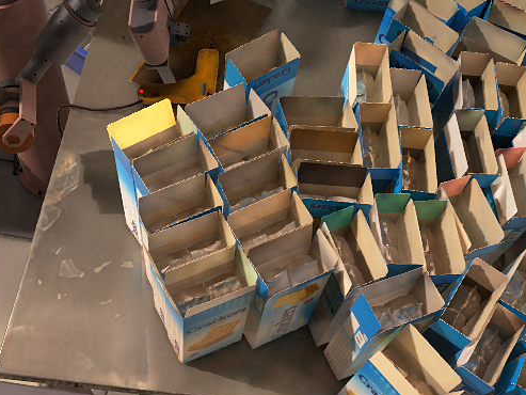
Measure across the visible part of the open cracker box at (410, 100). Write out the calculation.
Physical span ≈ 10.4 cm
Endpoints: (410, 69), (410, 127)
Apparent span = 127 − 69 = 58 px
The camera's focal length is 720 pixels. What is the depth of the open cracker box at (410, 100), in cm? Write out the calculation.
Depth = focal length × physical span / apparent span = 720 × 10.4 / 58 = 129.1 cm
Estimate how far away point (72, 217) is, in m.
1.323
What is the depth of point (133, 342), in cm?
124.7
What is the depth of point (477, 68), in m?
1.260
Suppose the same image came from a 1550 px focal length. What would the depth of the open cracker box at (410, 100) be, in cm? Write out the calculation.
Depth = focal length × physical span / apparent span = 1550 × 10.4 / 58 = 277.9 cm
